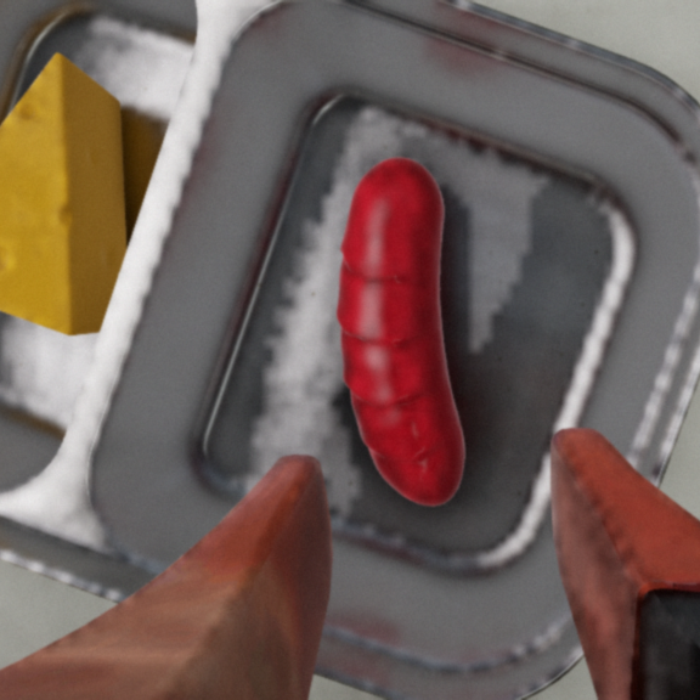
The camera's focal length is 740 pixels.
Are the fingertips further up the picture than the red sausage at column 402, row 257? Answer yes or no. no
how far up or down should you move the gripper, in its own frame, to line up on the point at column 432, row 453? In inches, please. down by 1.2 inches
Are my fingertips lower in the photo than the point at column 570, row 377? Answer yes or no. yes
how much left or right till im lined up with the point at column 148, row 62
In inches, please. left by 3.3 inches
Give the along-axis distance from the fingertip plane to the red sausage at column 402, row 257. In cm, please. 8.2 centimeters
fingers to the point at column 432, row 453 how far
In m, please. 0.070 meters
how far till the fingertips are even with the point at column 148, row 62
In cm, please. 13.4 centimeters
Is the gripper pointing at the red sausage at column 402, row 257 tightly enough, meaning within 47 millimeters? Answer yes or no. yes
